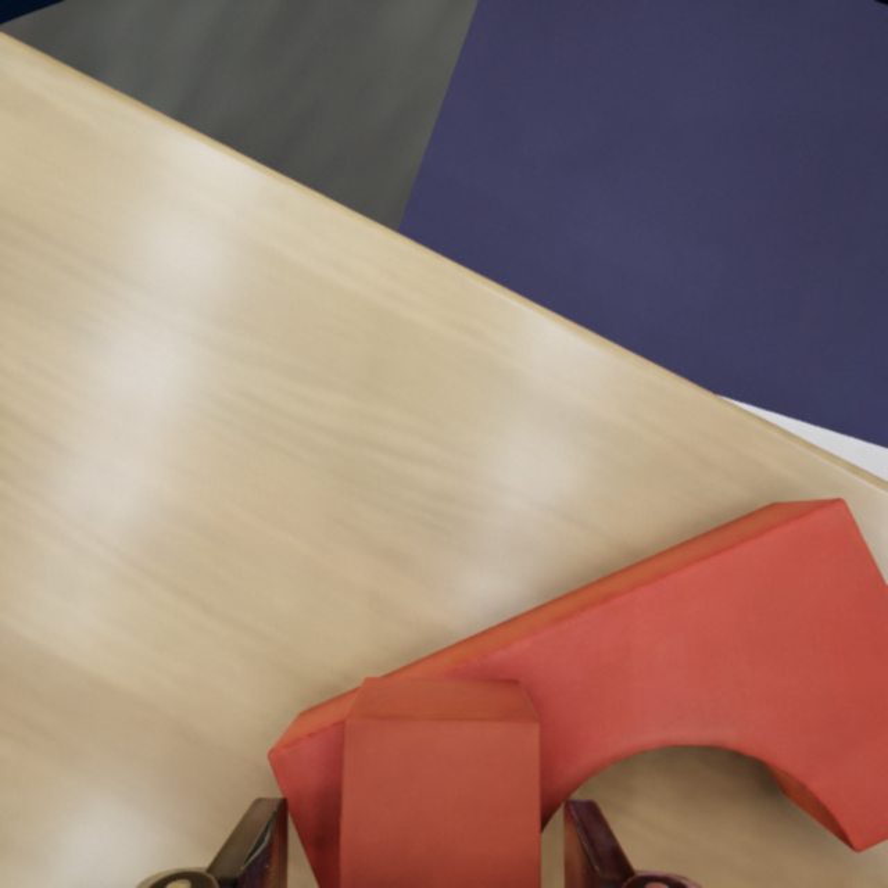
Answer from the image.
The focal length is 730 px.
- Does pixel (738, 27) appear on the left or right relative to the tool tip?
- Right
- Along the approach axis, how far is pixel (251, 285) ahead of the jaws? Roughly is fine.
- About 0.05 m
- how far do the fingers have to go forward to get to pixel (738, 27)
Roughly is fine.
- About 0.16 m
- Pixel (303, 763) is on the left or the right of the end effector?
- Left
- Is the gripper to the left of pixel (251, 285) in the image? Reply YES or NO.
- NO
